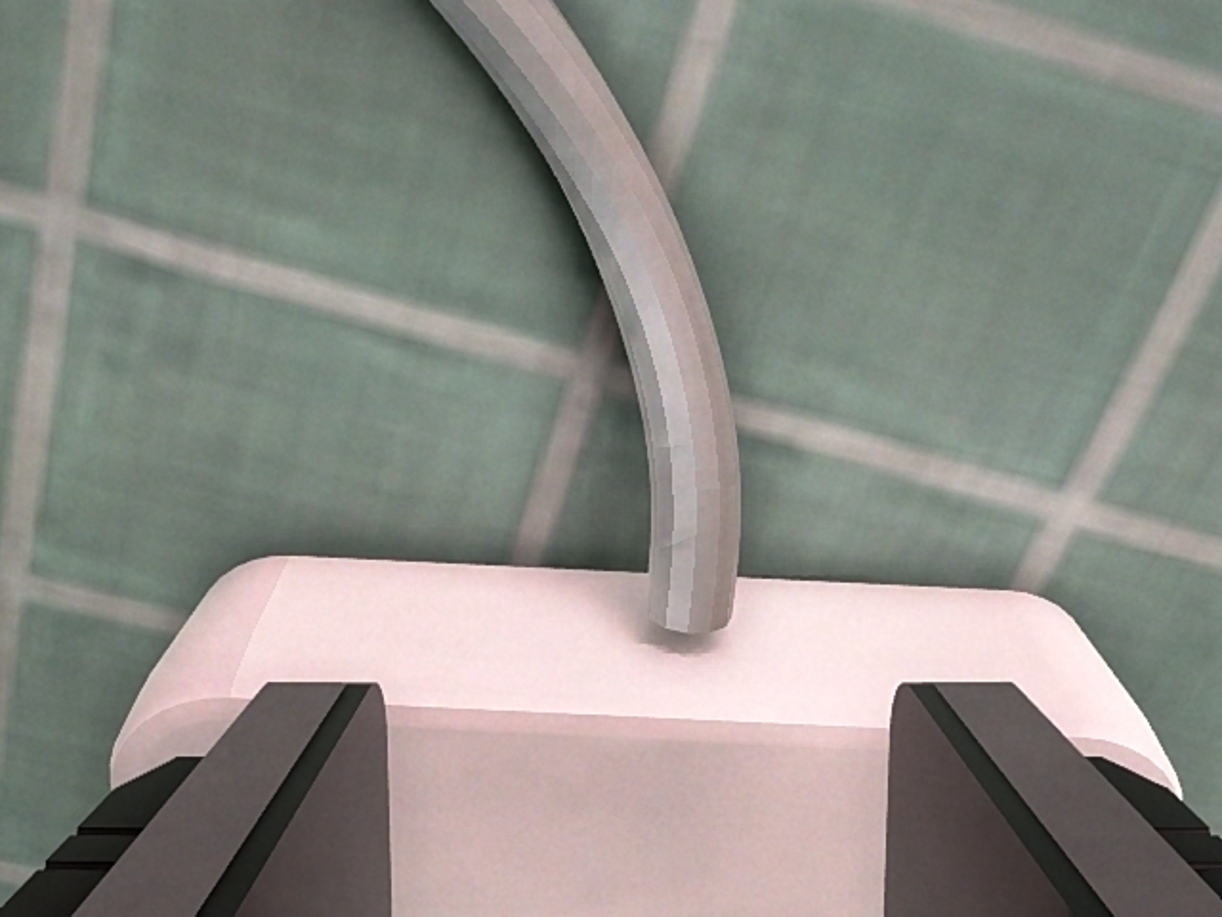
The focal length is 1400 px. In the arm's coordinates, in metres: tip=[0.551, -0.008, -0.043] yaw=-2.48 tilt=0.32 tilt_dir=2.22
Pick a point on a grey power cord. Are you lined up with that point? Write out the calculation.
Grey power cord: at (579, 94)
Going straight down, the gripper lands at: (631, 468)
Error right in the picture ≈ -0.004 m
Error up in the picture ≈ 0.036 m
Picture right, in the arm's axes = (cos(yaw), sin(yaw)) = (cos(-2.48), sin(-2.48)) = (-0.789, -0.614)
Picture up, in the arm's axes = (-sin(yaw), cos(yaw)) = (0.614, -0.789)
Move = error right · picture right + error up · picture up = -0.004 · (-0.789, -0.614) + 0.036 · (0.614, -0.789) = (0.025, -0.026) m
Target = tip + move = (0.551, -0.008) + (0.025, -0.026) = (0.576, -0.034) m
Distance to move = √(0.025² + (-0.026)²) = 0.036 m
Lined up (within 0.02 m)? 0.036 ≥ 0.02, so no
